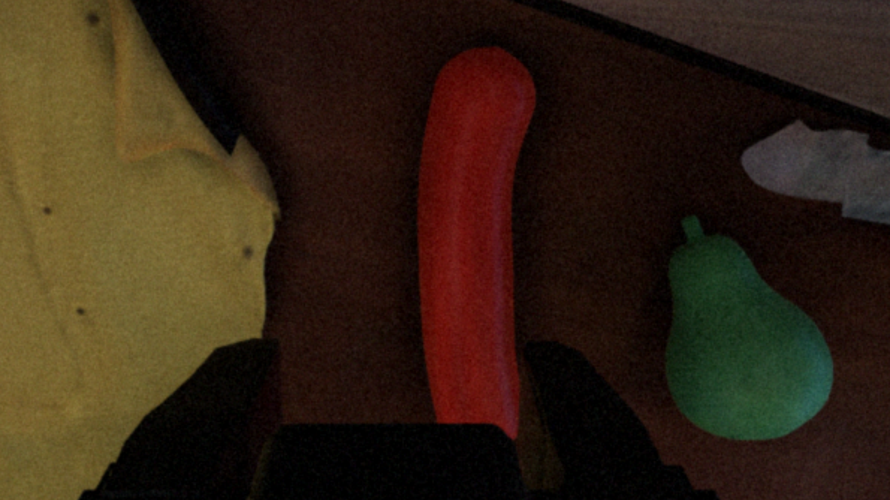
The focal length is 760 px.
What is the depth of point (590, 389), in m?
0.131
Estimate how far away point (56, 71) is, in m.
0.195
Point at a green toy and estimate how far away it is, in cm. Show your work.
Position in the image: (747, 361)
Opposite edges: (670, 393), (774, 291)
Size in the image = sqrt((774 - 670)^2 + (393 - 291)^2) = 146 px
Real size: about 3.8 cm
Depth = focal length * real size / size in the image = 760 * 3.8 / 146 = 19.8 cm
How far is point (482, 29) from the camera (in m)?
0.194
